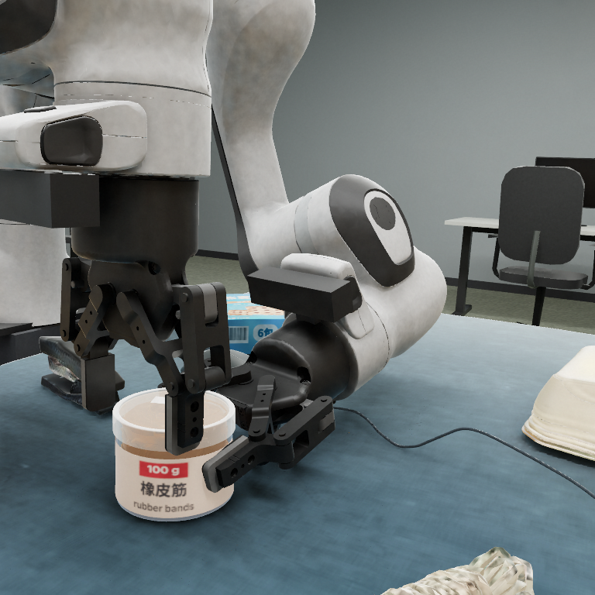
Is the spot at pixel x=139, y=101 located more distant from the camera compared to the spot at pixel x=514, y=448? Answer yes or no.
Answer:
No
The spot at pixel x=260, y=120: less than 30 centimetres from camera? Answer yes or no.
Answer:
No
How far does the camera sit from the spot at pixel x=237, y=328?
Answer:
Approx. 75.6 centimetres
depth from camera for the spot at pixel x=190, y=362
Answer:
Approx. 33.2 centimetres
